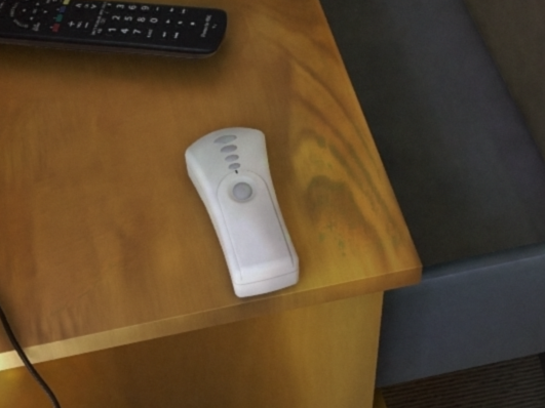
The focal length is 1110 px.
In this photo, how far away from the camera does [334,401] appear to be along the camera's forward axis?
93.9 centimetres

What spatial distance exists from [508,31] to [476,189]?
170mm

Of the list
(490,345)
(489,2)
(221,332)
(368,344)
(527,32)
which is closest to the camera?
(221,332)

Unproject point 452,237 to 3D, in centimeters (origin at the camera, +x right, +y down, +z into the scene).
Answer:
(16.9, 3.1, 107.1)

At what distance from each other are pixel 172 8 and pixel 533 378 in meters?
0.89

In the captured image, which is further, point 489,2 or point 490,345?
point 489,2

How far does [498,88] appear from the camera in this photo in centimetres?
117.9

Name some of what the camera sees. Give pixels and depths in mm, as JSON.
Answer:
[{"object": "black remote control", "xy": [7, 9], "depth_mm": 908}, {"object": "white remote", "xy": [244, 243], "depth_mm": 760}]

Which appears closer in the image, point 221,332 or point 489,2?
point 221,332

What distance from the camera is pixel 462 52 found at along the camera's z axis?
1210mm

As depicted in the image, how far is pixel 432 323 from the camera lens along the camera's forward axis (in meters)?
0.92

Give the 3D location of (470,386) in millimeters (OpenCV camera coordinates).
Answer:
(271, 251, 1564)

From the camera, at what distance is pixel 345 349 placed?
2.852 ft

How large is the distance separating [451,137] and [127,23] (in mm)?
396

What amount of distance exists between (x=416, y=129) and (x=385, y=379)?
0.29 meters

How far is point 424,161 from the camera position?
1125 mm

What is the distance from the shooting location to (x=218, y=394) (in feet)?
2.89

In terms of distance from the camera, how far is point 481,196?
1098 mm
